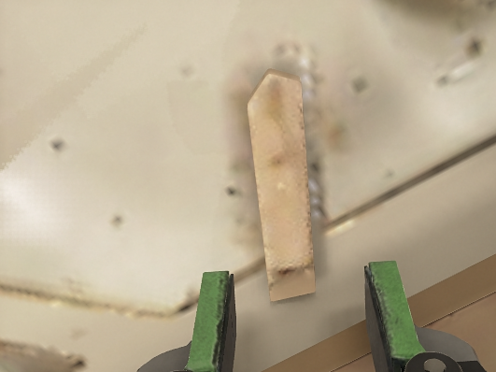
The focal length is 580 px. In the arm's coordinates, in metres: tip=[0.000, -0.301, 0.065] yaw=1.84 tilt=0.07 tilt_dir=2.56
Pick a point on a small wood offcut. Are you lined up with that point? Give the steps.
Small wood offcut: at (290, 241)
Where the gripper would land: (288, 224)
Offset right in the picture ≈ 0.000 m
Offset up in the picture ≈ -0.007 m
Picture right, in the arm's axes = (cos(yaw), sin(yaw)) = (cos(1.84), sin(1.84)) = (-0.266, 0.964)
Picture up, in the arm's axes = (-sin(yaw), cos(yaw)) = (-0.964, -0.266)
Move = offset right × picture right + offset up × picture up = 0.000 × (-0.266, 0.964) + (-0.007) × (-0.964, -0.266) = (0.007, 0.002) m
Target = tip + move = (0.000, -0.301) + (0.007, 0.002) = (0.007, -0.299) m
Length of the move = √(0.007² + 0.002²) = 0.007 m
Lined up (within 0.02 m)? 0.007 < 0.02, so yes
